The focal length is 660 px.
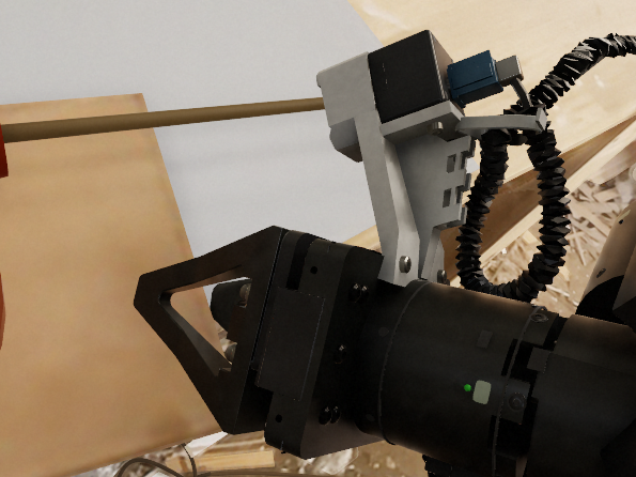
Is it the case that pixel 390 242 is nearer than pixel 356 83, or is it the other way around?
pixel 390 242

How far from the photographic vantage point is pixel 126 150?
32.5 centimetres

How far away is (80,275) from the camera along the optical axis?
287mm

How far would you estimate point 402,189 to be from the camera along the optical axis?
234mm

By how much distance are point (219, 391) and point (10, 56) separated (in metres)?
0.232

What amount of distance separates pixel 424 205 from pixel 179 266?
93mm

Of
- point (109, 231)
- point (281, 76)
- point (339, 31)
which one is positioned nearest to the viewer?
point (109, 231)

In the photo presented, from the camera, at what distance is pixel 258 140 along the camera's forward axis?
14.60 inches

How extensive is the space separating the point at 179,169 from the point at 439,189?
0.162m

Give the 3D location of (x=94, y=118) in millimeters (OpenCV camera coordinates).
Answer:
(-100, -54, 294)

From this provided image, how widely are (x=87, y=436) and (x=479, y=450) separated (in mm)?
153

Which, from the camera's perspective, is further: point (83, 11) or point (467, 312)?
point (83, 11)

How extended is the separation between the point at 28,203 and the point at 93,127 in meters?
0.046

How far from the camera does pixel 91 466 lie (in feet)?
0.829

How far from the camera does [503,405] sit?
18.6 cm

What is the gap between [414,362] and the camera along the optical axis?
201mm

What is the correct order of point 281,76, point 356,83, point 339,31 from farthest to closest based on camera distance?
point 339,31 → point 281,76 → point 356,83

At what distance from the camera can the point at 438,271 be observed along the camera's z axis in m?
0.250

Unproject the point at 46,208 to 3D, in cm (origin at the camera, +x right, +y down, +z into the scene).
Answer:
(-12.3, -1.4, 29.7)

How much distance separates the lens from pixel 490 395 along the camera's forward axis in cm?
18.9

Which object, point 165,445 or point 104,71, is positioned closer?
point 165,445

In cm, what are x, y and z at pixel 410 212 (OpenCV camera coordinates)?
(3.3, -0.9, 23.4)
